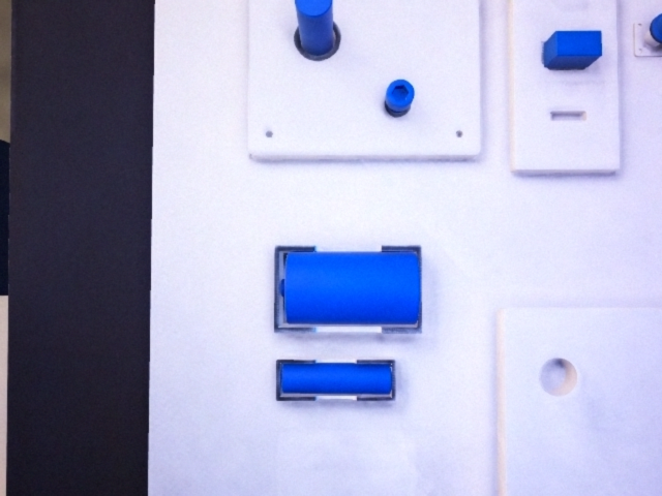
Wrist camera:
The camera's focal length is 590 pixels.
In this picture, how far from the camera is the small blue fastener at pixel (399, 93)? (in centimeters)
Around 26.8 centimeters.
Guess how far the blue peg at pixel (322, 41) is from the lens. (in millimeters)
Around 269 millimeters.
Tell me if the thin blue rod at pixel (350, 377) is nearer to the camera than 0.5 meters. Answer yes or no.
Yes.
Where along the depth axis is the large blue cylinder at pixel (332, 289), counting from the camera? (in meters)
Around 0.253 meters.
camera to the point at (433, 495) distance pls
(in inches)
Around 11.1 inches.
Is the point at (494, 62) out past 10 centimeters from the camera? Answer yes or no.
Yes.
